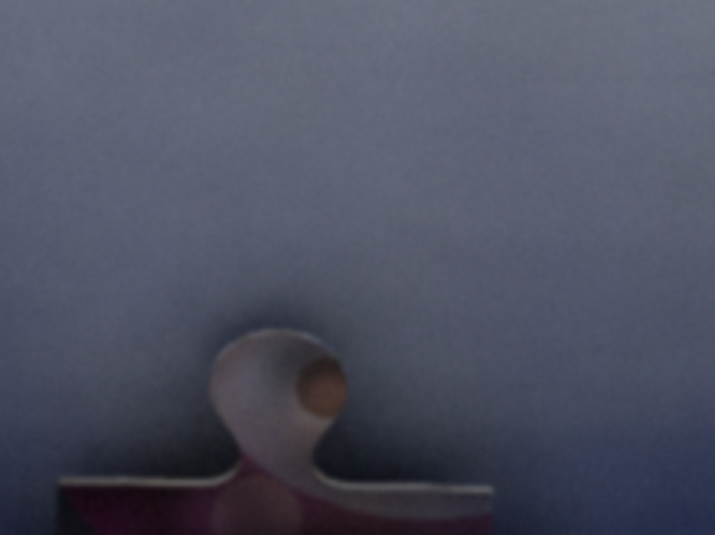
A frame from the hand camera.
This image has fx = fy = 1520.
point (657, 148) depth from viewpoint ... 116 millimetres
point (73, 370) depth from viewpoint ... 114 millimetres
point (592, 445) depth from viewpoint ... 118 millimetres
point (301, 246) depth from viewpoint ... 114 millimetres
point (253, 477) depth from viewpoint ... 102 millimetres
point (96, 148) depth from viewpoint ... 112 millimetres
